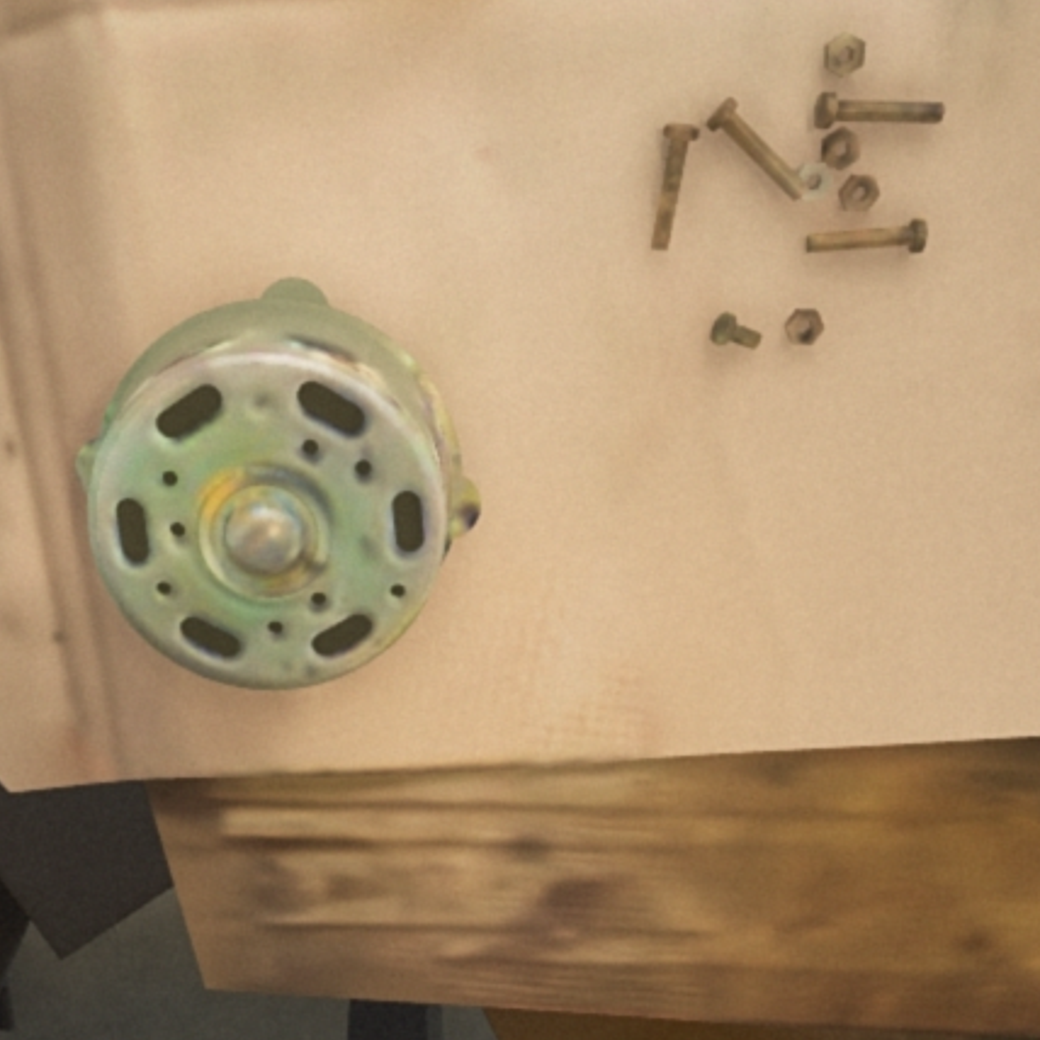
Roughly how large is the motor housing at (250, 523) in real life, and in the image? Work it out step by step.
True size ≈ 8.4 cm
Endpoints: (160, 653), (384, 333)
Apparent size = sqrt((384 - 160)^2 + (653 - 333)^2) = 391 px
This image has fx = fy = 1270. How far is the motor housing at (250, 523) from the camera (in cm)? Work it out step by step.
Depth = focal length * true size / apparent size = 1270 * 8.4 / 391 = 27.3 cm
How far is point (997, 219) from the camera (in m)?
0.259
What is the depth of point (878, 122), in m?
0.251
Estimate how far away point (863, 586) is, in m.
0.298
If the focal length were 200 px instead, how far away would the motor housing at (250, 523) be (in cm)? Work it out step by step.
Depth = focal length * true size / apparent size = 200 * 8.4 / 391 = 4.3 cm
